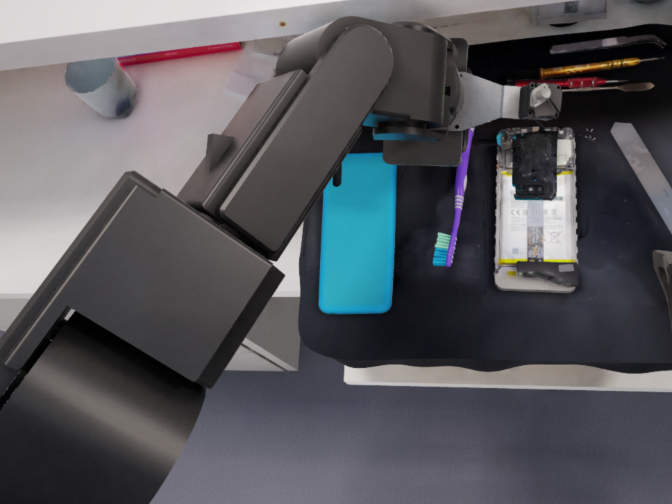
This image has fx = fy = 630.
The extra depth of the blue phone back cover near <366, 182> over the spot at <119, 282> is 0.286 m.
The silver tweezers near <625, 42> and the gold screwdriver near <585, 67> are 0.047 m apart.
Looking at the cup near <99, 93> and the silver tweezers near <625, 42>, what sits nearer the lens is the silver tweezers.
